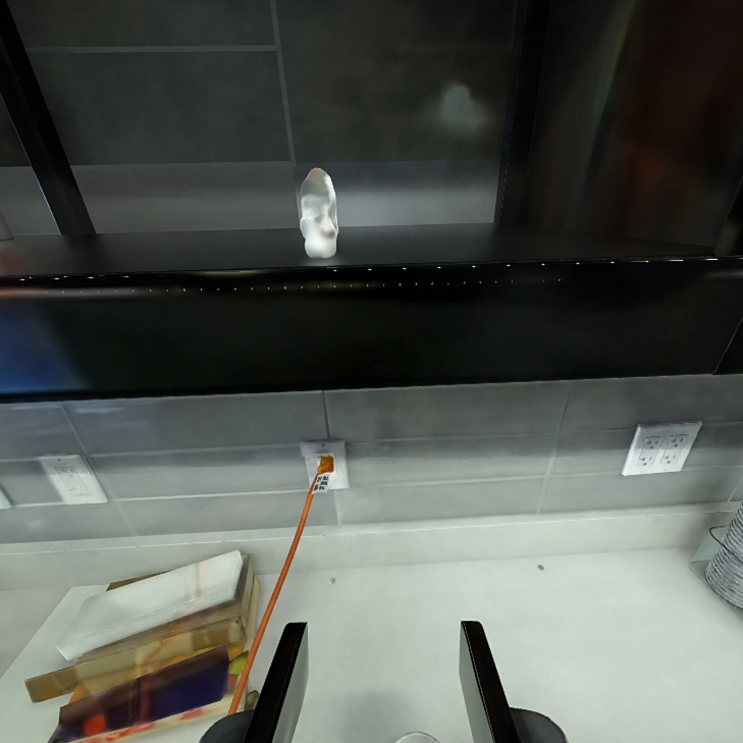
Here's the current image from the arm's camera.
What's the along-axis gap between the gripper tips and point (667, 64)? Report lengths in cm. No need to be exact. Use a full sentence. Along the tool axis, point (667, 64) sits beyond the tool tip by 11 centimetres.
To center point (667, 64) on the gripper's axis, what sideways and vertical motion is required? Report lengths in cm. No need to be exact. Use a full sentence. In the gripper's own frame, pointing the fingers straight at point (667, 64) calls for a shift of 17 centimetres to the right and 27 centimetres up.
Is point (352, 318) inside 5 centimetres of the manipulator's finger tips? no
